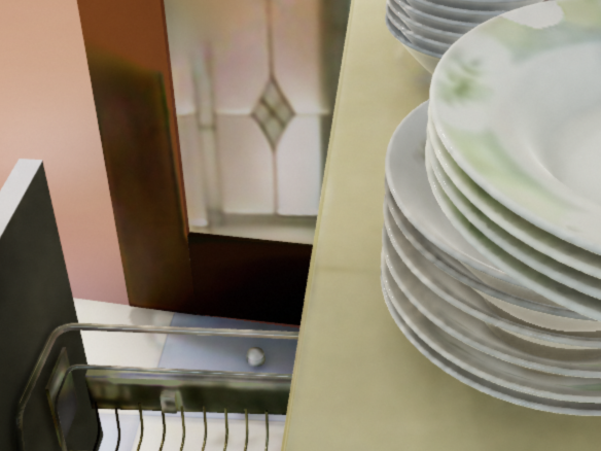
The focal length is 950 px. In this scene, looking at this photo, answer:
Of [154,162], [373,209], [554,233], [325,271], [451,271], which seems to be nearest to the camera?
[554,233]

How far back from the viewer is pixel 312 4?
55.87 inches

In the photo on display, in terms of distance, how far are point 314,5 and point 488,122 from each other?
3.644 feet

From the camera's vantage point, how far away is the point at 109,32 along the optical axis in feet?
4.961

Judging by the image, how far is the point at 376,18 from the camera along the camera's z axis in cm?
90.7

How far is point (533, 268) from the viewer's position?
30.4 centimetres

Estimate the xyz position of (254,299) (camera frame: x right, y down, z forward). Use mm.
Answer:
(-85, 138, 1795)

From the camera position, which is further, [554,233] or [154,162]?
[154,162]

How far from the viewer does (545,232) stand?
306mm

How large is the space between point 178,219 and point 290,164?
9.69 inches

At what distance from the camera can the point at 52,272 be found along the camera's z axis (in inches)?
33.53

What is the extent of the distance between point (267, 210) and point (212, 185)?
0.338ft

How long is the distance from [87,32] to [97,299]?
1.905ft

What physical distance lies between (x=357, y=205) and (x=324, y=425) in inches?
7.91

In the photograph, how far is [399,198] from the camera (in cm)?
45.5

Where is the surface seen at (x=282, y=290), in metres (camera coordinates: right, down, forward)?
(-0.033, 0.121, 1.770)

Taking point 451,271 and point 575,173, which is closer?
point 575,173

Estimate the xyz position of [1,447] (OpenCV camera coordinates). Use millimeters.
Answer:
(-229, 171, 756)

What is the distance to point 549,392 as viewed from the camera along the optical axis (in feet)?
1.433

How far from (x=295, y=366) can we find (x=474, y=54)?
23.1cm

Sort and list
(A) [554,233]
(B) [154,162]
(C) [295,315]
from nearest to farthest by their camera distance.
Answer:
(A) [554,233] < (B) [154,162] < (C) [295,315]

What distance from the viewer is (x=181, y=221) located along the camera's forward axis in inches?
67.50

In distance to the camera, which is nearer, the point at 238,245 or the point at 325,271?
the point at 325,271
